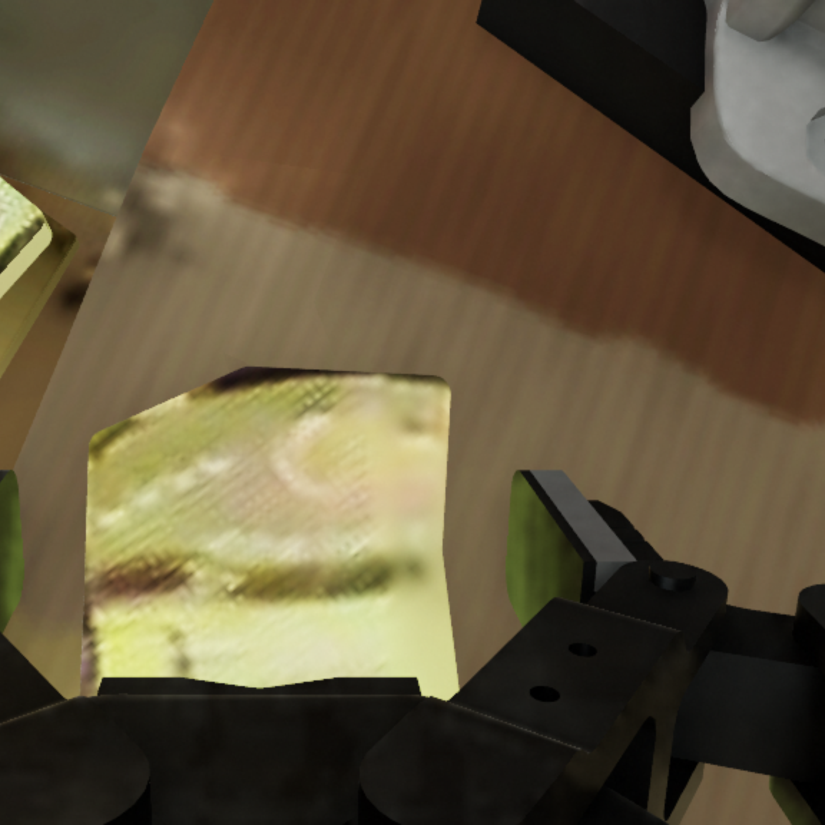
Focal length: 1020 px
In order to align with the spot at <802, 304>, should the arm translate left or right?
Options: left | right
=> right
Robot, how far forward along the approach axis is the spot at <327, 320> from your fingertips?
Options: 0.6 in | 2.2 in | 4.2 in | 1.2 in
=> 1.2 in
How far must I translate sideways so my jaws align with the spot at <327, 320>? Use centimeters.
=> right: 1.1 cm
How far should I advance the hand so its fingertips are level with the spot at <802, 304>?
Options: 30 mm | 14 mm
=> 30 mm
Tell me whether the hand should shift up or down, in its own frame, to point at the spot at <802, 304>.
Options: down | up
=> up
